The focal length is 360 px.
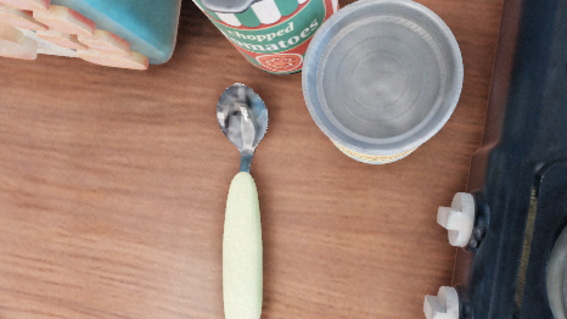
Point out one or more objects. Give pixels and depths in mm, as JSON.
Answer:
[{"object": "small spoon", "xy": [246, 285], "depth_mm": 199}]

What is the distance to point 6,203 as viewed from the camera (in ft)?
0.843

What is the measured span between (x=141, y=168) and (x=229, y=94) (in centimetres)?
7.3

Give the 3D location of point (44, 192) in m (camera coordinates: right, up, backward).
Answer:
(-0.145, -0.023, -0.251)

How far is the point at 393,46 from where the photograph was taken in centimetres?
15.8

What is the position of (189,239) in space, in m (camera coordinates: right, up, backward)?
(-0.054, -0.049, -0.227)

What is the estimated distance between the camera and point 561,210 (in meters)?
0.137

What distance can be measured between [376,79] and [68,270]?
0.717ft

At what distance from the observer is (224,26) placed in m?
0.166

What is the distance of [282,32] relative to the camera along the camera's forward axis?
0.546ft

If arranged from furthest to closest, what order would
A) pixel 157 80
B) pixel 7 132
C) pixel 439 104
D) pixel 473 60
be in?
pixel 7 132
pixel 157 80
pixel 473 60
pixel 439 104

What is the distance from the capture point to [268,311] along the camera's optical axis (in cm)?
21.2

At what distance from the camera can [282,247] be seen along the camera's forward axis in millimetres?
213

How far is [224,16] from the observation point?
153 mm

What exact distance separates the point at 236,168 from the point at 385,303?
0.117 meters

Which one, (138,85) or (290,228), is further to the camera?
(138,85)

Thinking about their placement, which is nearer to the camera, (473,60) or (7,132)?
(473,60)

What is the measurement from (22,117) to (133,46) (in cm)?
10.7
